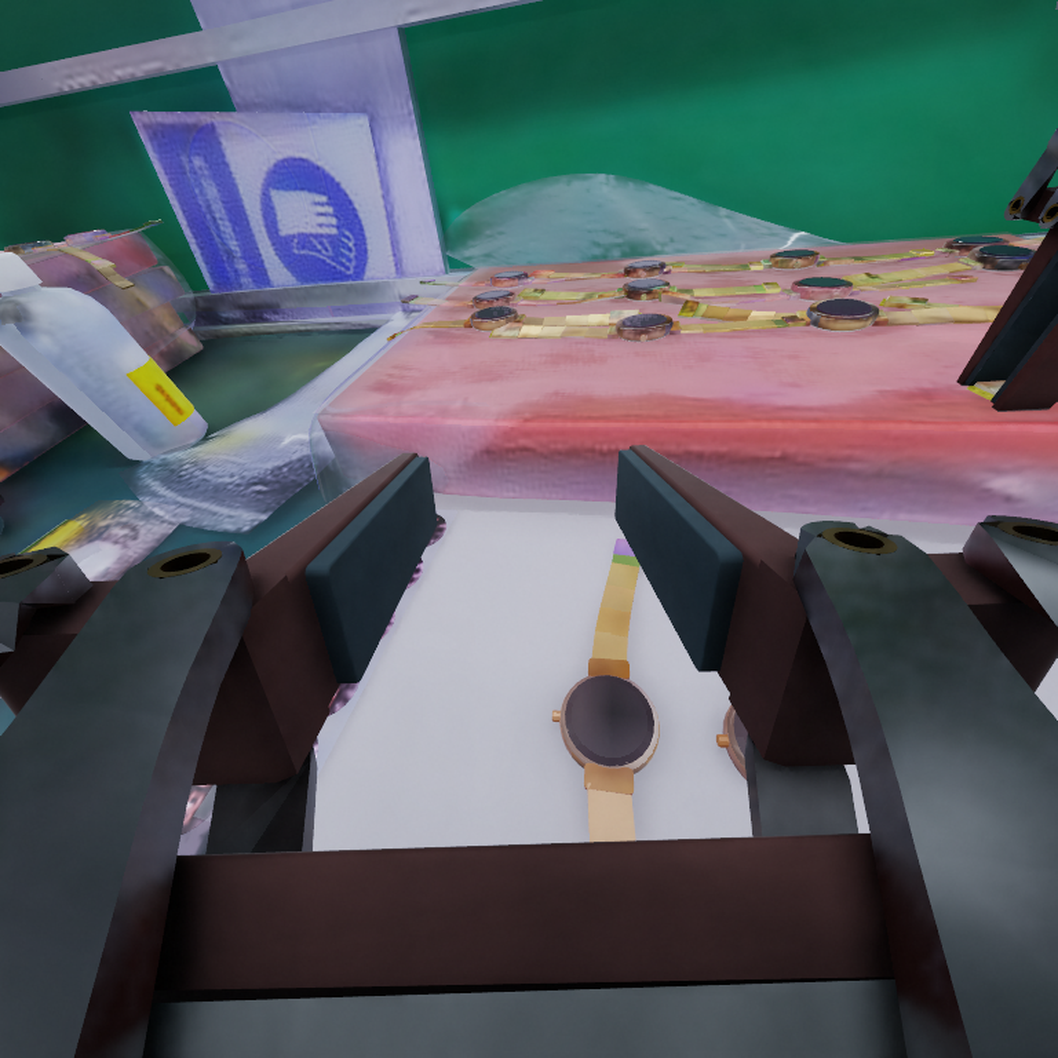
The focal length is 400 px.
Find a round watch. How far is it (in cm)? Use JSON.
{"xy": [867, 312], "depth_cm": 25.2}
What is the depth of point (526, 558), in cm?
23.4
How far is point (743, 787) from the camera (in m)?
0.146
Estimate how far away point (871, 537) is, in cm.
4.1
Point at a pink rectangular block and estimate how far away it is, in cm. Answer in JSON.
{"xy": [747, 358], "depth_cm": 24.6}
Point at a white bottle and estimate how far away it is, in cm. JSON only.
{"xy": [54, 349], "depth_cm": 29.1}
